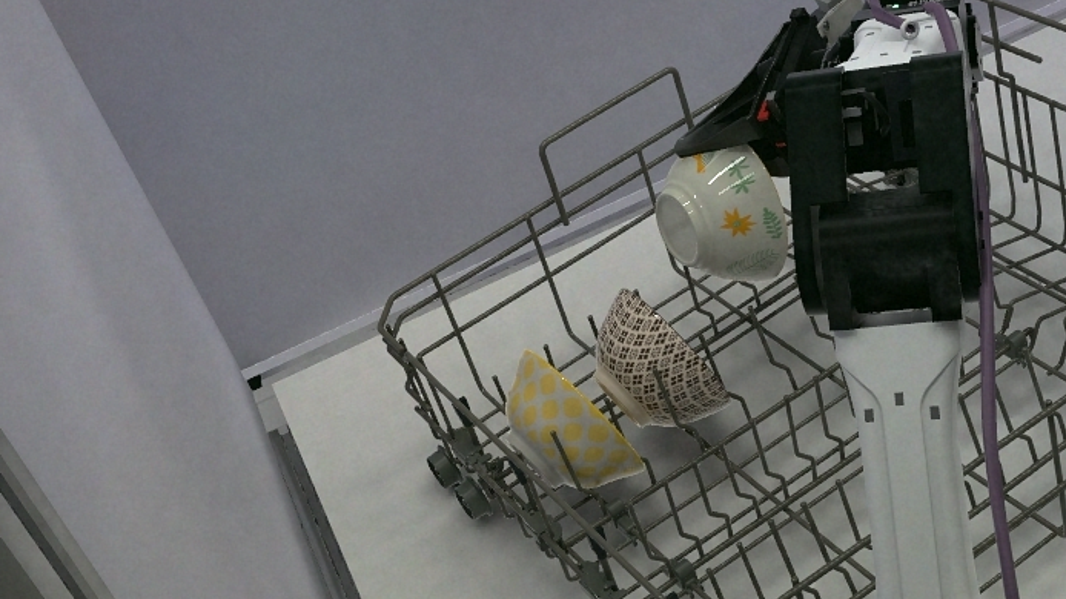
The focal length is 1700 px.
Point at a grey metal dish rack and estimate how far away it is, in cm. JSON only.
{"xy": [466, 455], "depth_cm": 124.2}
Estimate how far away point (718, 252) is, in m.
1.203
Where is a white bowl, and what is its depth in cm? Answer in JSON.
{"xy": [730, 205], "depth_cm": 118.7}
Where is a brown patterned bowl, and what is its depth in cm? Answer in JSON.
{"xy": [627, 358], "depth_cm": 121.4}
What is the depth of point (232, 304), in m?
1.499
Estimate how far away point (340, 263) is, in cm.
151.6
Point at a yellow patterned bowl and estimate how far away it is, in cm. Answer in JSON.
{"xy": [596, 463], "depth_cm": 119.2}
